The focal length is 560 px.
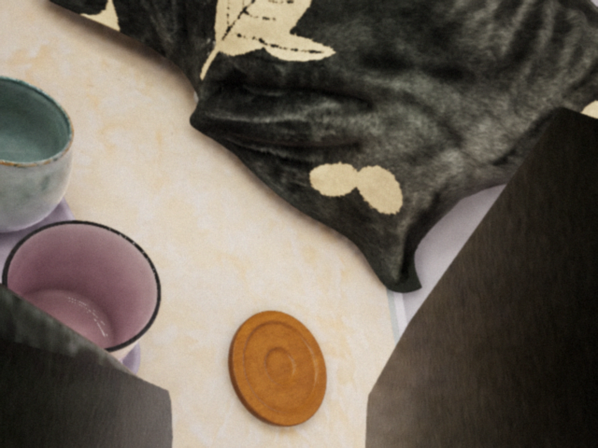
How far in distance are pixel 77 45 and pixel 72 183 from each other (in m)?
0.165

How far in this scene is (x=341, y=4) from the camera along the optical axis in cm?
49.0

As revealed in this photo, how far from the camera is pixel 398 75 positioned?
492mm

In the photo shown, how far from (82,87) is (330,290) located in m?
0.337

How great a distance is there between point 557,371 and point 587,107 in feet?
1.745

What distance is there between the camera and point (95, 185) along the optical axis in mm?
513

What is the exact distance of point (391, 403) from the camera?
2.36 inches

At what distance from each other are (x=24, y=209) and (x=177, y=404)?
20.1 cm

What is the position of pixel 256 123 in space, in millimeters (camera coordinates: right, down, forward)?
(-43, -101, 563)

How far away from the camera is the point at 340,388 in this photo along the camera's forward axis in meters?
0.584

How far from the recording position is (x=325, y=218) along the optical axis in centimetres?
63.3

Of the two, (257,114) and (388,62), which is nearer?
(388,62)

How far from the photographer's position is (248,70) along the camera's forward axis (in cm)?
53.8

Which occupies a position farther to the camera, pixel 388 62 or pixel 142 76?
pixel 142 76

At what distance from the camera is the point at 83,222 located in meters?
0.354

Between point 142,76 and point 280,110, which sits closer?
point 280,110

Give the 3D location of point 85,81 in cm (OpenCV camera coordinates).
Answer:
(-21.2, -14.1, 55.7)
